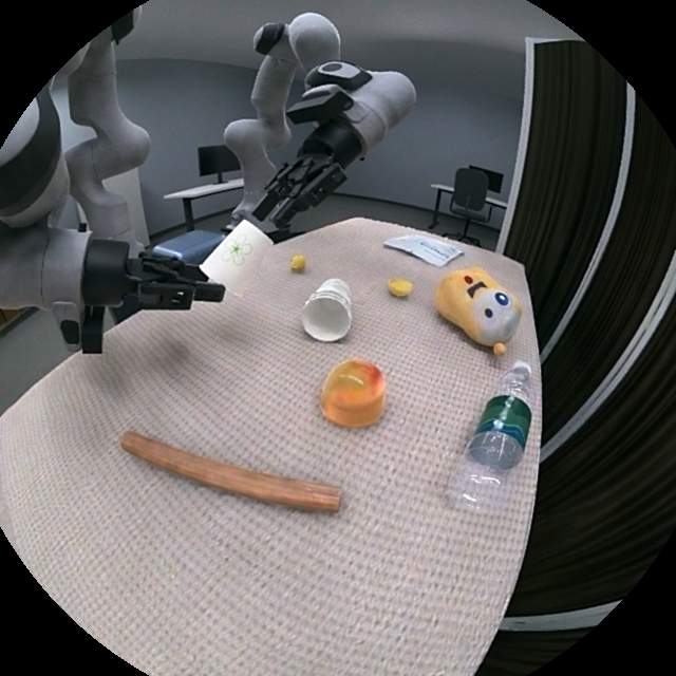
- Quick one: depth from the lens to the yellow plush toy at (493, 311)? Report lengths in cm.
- 35.4 cm
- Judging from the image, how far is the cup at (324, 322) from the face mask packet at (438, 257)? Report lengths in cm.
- 46.4 cm
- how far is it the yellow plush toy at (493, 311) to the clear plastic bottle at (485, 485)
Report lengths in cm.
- 27.1 cm
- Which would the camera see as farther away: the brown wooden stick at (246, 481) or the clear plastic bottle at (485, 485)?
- The brown wooden stick
